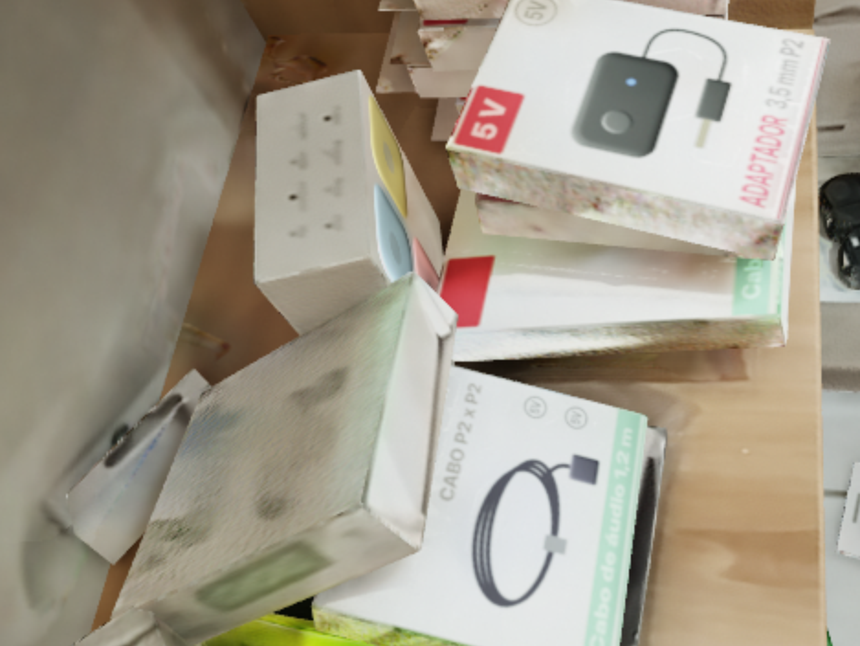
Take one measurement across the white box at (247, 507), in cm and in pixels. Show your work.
Real size ≈ 10.2 cm
Endpoints: (124, 580), (447, 392)
Apparent size = √((447 - 124)² + (580 - 392)²) = 374 px
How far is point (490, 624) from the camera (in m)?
0.263
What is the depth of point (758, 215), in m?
0.261
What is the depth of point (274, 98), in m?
0.306
